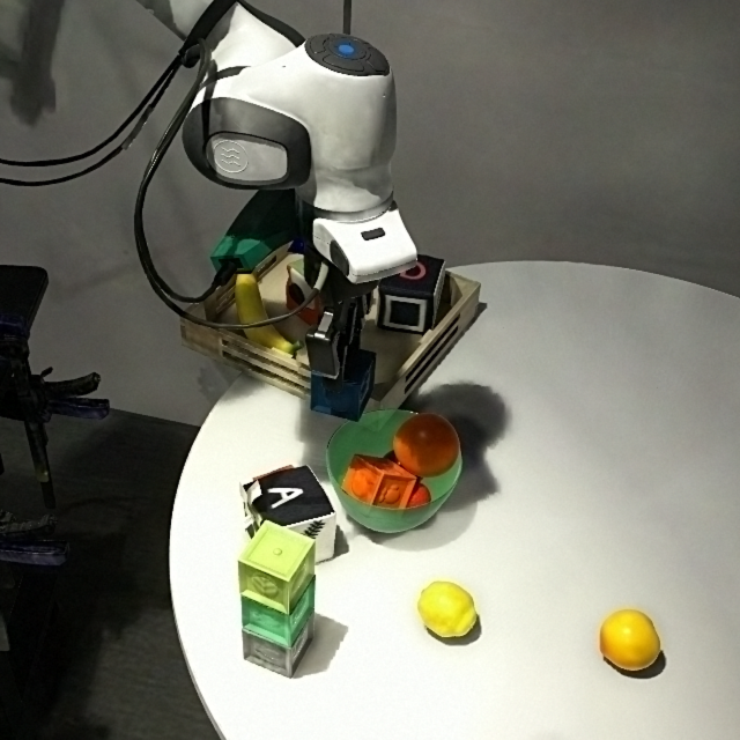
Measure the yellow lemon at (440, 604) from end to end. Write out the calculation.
Physical size ≈ 6.3 cm
Endpoints: (422, 591), (472, 627)
Size in pixels = √((472 − 422)² + (627 − 591)²) = 62 px
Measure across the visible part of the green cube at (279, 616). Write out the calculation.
Physical size ≈ 7.2 cm
Endpoints: (243, 626), (314, 607)
Size in pixels = √((314 − 243)² + (626 − 607)²) = 73 px
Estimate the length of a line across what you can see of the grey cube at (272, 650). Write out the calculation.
Physical size ≈ 7.1 cm
Endpoints: (243, 659), (311, 640)
Size in pixels = √((311 − 243)² + (659 − 640)²) = 71 px
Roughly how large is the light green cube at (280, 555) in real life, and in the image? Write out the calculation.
Physical size ≈ 7.4 cm
Endpoints: (260, 603), (291, 530)
Size in pixels = √((291 − 260)² + (603 − 530)²) = 79 px
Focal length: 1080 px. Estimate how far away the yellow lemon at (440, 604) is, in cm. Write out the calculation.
Depth = focal length × physical size / size in pixels = 1080 × 6.3 / 62 = 109.7 cm
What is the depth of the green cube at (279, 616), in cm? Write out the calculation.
Depth = focal length × physical size / size in pixels = 1080 × 7.2 / 73 = 106.5 cm
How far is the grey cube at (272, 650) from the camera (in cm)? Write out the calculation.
Depth = focal length × physical size / size in pixels = 1080 × 7.1 / 71 = 108.0 cm
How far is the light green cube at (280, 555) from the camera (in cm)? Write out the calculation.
Depth = focal length × physical size / size in pixels = 1080 × 7.4 / 79 = 101.2 cm
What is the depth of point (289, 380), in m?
1.380
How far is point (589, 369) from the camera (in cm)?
144.5
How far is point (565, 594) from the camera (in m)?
1.170
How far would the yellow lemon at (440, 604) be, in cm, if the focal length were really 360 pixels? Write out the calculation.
Depth = focal length × physical size / size in pixels = 360 × 6.3 / 62 = 36.6 cm
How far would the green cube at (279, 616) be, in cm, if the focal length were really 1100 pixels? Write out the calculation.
Depth = focal length × physical size / size in pixels = 1100 × 7.2 / 73 = 108.5 cm
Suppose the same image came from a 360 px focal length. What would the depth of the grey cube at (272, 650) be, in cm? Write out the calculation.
Depth = focal length × physical size / size in pixels = 360 × 7.1 / 71 = 36.0 cm
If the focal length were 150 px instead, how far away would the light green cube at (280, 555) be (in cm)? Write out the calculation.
Depth = focal length × physical size / size in pixels = 150 × 7.4 / 79 = 14.1 cm
